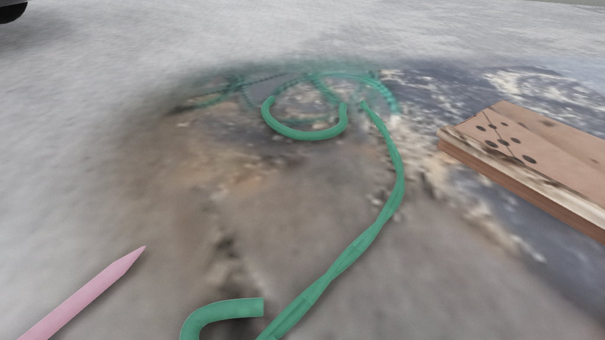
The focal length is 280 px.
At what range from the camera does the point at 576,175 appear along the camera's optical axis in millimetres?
195

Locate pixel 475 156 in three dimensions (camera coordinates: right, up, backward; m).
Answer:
(0.128, 0.010, -0.203)

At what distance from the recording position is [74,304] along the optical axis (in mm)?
124

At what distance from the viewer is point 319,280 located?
0.457 ft

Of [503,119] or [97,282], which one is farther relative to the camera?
[503,119]

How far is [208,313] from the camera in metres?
0.122

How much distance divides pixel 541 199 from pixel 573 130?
4.15 inches

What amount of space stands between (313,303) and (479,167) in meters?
0.173

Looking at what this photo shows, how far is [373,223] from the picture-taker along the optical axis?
171 mm

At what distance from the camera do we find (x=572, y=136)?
23.5 centimetres

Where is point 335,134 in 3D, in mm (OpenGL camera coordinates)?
(29, 32, -248)

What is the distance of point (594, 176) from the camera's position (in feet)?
0.639

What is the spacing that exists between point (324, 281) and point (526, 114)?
260mm

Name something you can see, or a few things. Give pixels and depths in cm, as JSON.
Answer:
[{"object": "pink pointed stick", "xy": [49, 321], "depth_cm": 11.7}, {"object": "green cord", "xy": [295, 310], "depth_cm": 12.8}]

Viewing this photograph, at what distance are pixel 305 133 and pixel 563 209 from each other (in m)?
0.187

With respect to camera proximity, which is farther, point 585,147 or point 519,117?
point 519,117

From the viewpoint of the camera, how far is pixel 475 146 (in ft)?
0.672

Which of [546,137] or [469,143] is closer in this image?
[469,143]
